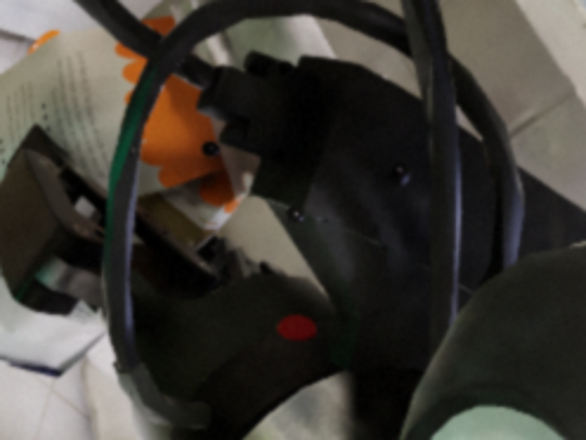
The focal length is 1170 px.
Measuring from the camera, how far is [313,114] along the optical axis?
26.5cm

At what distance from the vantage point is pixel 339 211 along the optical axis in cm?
26.5

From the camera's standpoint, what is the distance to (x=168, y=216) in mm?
427

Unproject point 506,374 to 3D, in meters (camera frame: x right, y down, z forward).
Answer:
(0.033, 0.024, 0.186)

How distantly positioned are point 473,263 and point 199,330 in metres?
0.081

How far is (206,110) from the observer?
0.828ft

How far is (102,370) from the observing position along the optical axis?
0.722 meters

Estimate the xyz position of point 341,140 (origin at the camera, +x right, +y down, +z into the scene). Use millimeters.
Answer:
(11, -18, 262)

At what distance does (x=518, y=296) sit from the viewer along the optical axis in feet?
0.643

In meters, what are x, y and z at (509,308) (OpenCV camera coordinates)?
(0.035, 0.014, 0.196)

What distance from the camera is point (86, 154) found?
0.415 meters

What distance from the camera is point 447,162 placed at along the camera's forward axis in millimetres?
241

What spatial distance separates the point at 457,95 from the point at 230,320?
0.395 ft

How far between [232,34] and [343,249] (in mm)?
170

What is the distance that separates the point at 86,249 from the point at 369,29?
5.58 inches

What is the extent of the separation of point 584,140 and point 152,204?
45.6cm

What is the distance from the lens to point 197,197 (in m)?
0.424
